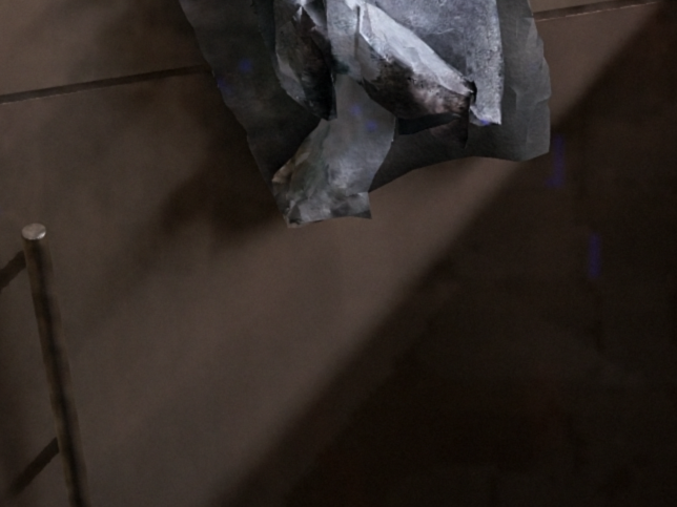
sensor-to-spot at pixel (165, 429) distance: 111.3 centimeters
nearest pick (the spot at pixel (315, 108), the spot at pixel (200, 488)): the spot at pixel (315, 108)
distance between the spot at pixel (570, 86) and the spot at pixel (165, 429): 28.4 centimeters
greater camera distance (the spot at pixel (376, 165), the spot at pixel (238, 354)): the spot at pixel (238, 354)
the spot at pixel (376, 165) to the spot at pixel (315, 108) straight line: 5.0 centimeters
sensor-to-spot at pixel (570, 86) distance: 101.4 centimeters
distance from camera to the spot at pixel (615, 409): 117.9 centimeters
